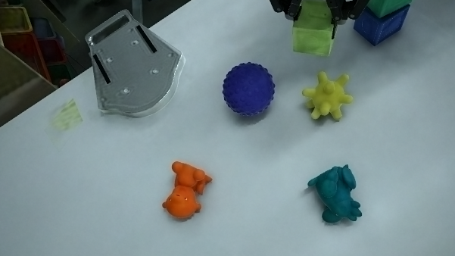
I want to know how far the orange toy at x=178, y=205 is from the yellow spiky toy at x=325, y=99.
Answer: approximately 27 cm
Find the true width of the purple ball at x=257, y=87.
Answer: approximately 8 cm
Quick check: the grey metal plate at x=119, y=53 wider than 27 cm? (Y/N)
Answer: N
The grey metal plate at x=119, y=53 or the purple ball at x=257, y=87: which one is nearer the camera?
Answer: the purple ball
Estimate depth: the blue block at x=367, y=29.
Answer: approximately 50 cm
